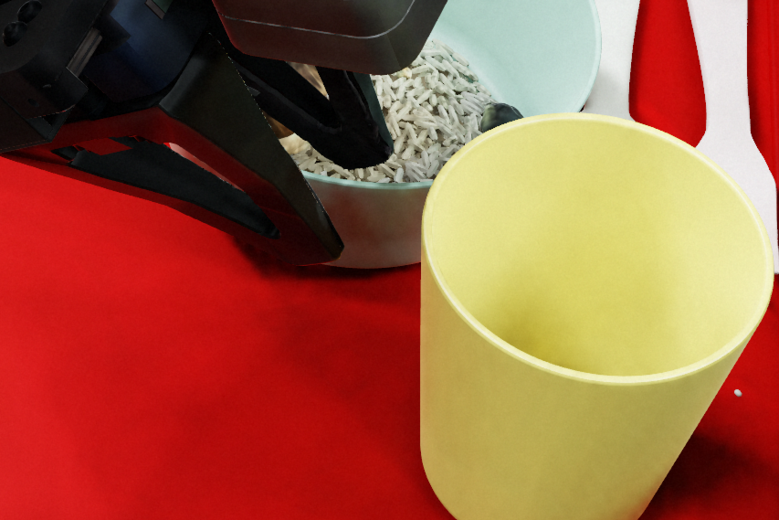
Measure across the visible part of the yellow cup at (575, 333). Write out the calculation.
Actual span ≈ 7.1 cm
Edge pixels: (420, 332), (751, 335)
Span in pixels = √((751 - 420)² + (335 - 332)²) = 331 px
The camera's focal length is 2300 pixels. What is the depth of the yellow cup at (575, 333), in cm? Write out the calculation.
Depth = focal length × actual span / span in pixels = 2300 × 7.1 / 331 = 49.3 cm
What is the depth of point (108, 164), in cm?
51.8
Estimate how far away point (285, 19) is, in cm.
43.5
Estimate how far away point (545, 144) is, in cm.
51.9
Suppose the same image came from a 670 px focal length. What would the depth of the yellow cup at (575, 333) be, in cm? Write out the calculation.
Depth = focal length × actual span / span in pixels = 670 × 7.1 / 331 = 14.4 cm
